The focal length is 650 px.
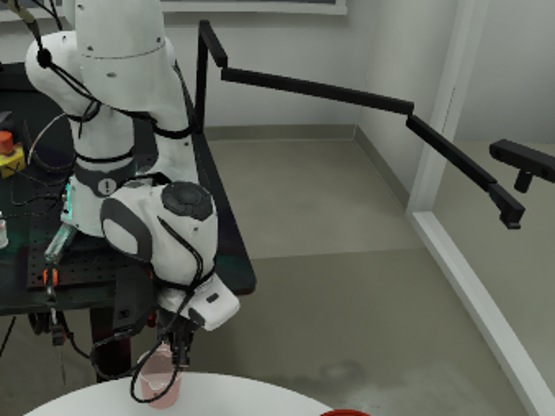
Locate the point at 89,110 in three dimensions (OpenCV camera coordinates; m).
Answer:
(-0.317, -0.172, 1.081)

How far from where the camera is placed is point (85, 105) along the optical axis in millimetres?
1074

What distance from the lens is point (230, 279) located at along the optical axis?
124.5cm

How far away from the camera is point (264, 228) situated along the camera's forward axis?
2.850 meters

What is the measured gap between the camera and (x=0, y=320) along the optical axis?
2195mm

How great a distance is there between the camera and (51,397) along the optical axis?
195.0cm

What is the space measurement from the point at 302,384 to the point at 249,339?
0.261m

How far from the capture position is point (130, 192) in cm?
88.9

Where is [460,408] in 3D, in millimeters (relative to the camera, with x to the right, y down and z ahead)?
(654, 676, 2152)

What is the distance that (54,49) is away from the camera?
101.8cm

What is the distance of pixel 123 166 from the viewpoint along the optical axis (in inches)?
46.08

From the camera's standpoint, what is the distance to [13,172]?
146.5 cm

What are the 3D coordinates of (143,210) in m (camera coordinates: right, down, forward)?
(-0.179, 0.002, 0.864)
